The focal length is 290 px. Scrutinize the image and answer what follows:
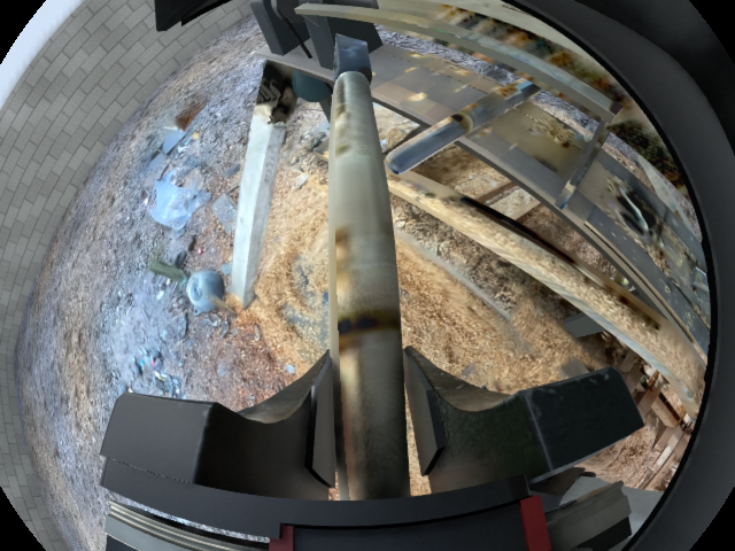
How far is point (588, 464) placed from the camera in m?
0.623

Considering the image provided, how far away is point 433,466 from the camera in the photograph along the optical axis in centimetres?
8.9

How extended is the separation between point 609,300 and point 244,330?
4.525 feet

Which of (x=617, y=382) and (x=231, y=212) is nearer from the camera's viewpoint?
(x=617, y=382)

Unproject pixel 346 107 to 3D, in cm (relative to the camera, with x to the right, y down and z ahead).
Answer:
(-1.5, -11.5, 17.6)

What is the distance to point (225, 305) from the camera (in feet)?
4.489

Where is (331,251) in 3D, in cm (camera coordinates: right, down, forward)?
(-1.8, -1.1, 14.1)

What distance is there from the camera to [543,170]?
355 millimetres

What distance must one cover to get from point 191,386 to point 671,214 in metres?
1.913

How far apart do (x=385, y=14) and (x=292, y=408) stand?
45.2 centimetres

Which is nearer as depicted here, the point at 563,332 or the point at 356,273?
the point at 356,273

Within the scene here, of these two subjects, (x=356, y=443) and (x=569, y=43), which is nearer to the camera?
(x=356, y=443)

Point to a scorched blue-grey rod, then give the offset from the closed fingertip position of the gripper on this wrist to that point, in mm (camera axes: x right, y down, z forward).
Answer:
(416,145), offset (64, -206, 213)

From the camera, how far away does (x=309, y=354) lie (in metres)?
1.092

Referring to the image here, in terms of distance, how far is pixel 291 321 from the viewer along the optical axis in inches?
45.33

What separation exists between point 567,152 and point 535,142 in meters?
0.056

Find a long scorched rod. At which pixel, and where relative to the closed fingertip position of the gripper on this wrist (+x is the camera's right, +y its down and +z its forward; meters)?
[358,468], offset (-0.004, 0.043, -0.041)

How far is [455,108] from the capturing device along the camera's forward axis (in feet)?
1.396

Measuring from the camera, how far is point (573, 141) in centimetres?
35.5
